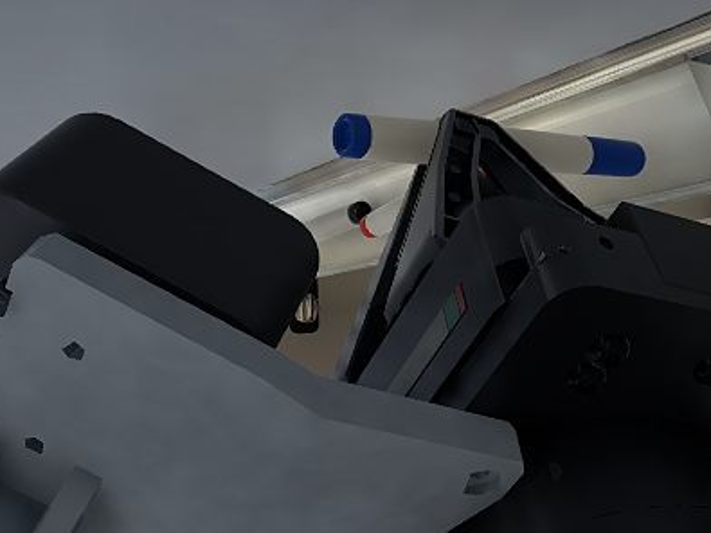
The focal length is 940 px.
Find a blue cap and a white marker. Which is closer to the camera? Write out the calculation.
Blue cap: pixel (634, 161), depth: about 26.5 cm
White marker: pixel (382, 134), depth: about 21.2 cm
Compare the depths: 21.2 < 26.5
Answer: white marker
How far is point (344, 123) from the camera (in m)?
0.213
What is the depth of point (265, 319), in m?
0.117
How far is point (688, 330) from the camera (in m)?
0.128
